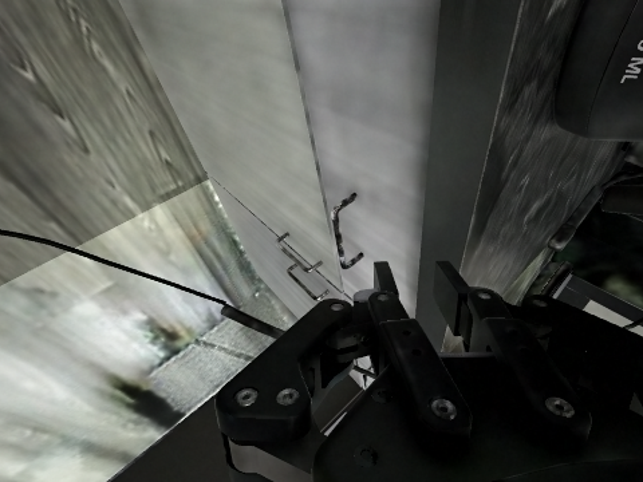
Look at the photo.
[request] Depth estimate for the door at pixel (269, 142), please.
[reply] Around 0.438 m
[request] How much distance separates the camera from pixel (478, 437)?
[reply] Around 0.069 m
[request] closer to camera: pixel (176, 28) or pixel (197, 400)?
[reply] Pixel (176, 28)
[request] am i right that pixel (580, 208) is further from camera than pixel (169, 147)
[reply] Nope
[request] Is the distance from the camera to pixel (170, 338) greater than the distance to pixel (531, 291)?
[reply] Yep
